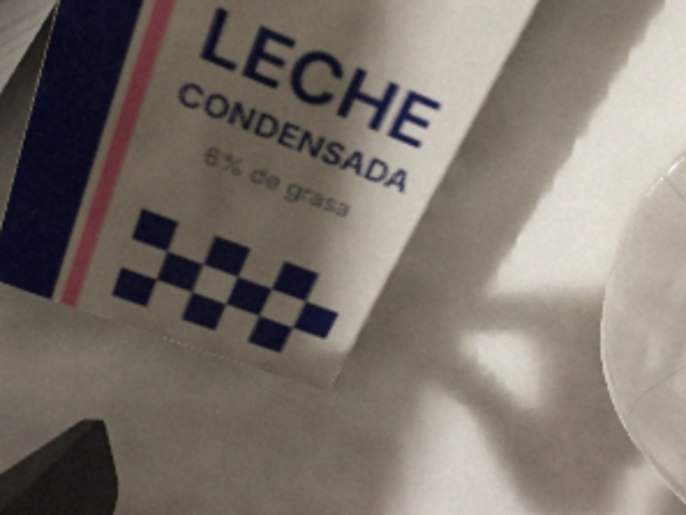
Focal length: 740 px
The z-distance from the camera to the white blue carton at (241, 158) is 0.113 meters.
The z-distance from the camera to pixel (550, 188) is 0.157 meters.
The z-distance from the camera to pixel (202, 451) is 0.202 meters.
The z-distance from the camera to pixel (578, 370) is 0.183 meters.
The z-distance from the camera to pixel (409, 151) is 0.111 meters.
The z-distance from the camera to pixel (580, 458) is 0.198 meters.
